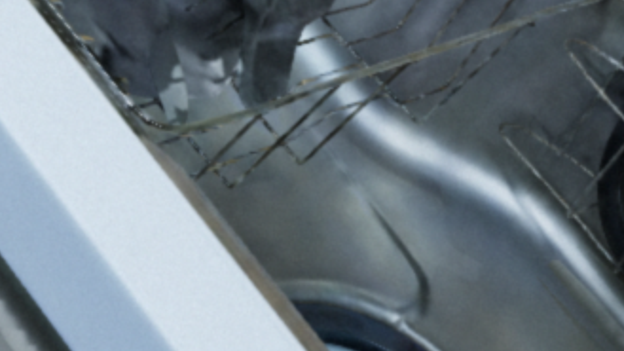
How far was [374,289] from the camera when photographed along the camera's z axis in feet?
3.440

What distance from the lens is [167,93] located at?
0.941m

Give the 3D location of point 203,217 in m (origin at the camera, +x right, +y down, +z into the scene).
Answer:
(-0.044, 0.017, 0.710)

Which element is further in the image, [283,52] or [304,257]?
[304,257]

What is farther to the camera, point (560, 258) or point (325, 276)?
point (560, 258)

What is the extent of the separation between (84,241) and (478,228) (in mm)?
502

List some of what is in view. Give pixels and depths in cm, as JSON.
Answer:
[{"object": "wire dish rack", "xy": [88, 52], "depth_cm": 76.6}]

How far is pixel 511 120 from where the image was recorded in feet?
3.681

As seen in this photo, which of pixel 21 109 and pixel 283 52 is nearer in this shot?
pixel 21 109

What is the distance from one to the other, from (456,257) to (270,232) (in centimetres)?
13.5

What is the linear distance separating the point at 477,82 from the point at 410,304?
15.5 centimetres

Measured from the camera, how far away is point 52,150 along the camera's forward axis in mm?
687

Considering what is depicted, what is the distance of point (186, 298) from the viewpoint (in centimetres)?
66.5

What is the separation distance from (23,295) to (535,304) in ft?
1.454

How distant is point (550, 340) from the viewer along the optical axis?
1.091 meters

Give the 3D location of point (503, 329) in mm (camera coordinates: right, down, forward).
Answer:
(118, 95, 1081)

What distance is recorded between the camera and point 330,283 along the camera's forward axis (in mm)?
1034

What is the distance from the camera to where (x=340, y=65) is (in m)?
1.147
